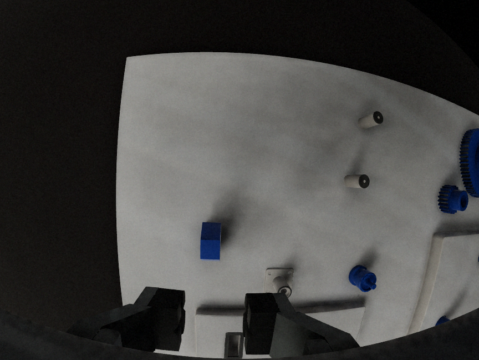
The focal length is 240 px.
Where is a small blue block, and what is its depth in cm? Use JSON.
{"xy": [212, 234], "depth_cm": 11.9}
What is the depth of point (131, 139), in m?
0.137
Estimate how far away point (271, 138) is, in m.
0.135
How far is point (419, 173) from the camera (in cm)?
13.4
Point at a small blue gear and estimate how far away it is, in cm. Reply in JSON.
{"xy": [447, 201], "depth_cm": 12.5}
